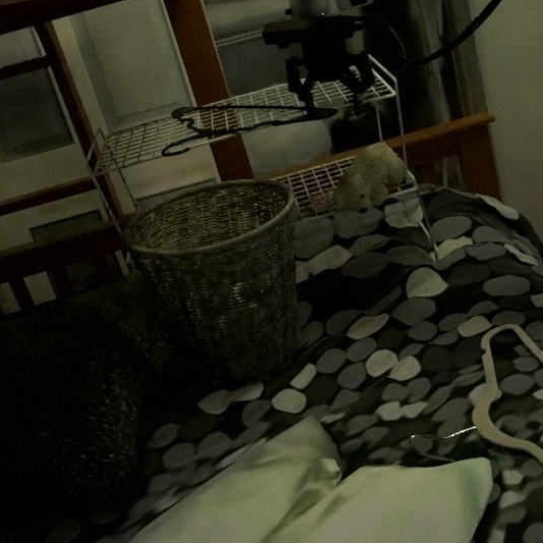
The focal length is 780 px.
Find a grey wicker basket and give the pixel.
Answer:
(215,367)

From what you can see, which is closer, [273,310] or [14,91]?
[273,310]

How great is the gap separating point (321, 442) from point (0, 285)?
6.324 ft

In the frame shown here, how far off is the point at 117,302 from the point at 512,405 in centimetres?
71.3

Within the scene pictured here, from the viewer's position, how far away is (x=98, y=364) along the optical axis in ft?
4.265

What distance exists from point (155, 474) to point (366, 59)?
70.5cm

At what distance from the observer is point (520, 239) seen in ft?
5.621

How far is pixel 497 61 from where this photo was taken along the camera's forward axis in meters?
2.495

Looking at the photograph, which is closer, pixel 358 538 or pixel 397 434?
pixel 358 538

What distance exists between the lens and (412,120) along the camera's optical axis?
2967 mm

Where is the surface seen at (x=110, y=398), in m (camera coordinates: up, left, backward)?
(-0.199, 0.252, -1.245)

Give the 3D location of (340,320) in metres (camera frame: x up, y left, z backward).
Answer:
(-0.086, -0.122, -1.363)

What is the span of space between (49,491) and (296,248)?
746 millimetres

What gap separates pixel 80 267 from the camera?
2.687m

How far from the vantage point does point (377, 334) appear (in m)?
1.261

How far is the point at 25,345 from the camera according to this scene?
1.301m

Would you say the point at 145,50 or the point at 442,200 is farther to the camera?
the point at 145,50

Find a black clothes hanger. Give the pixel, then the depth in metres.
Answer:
(327, 113), 1.298 metres

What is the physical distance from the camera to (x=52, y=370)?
1255 mm
